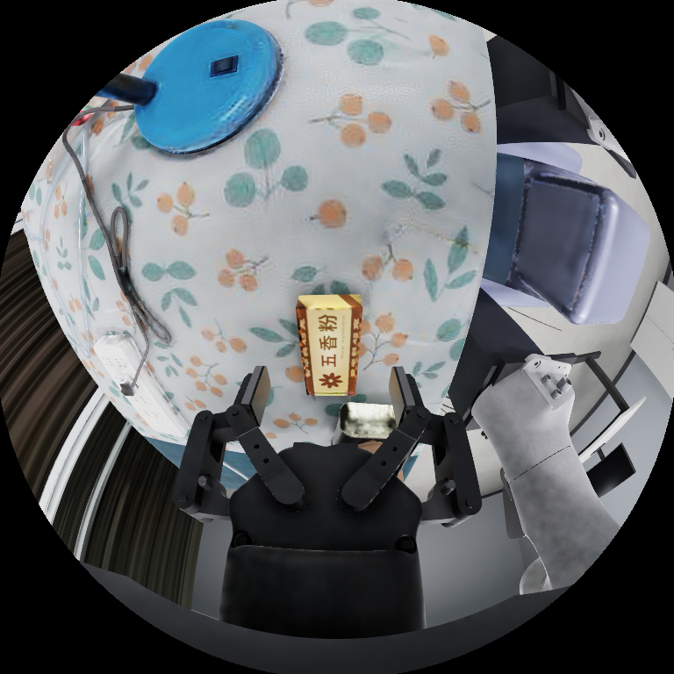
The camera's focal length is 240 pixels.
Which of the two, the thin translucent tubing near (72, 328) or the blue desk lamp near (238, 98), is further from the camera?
It's the thin translucent tubing.
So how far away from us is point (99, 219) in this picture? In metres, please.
Roughly 0.140 metres from the viewpoint.
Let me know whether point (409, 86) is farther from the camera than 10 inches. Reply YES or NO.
NO.
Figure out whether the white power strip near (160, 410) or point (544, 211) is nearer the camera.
Point (544, 211) is closer.
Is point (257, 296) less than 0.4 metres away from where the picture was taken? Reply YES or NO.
YES.
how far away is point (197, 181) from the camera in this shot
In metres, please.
It's 0.147 metres away.
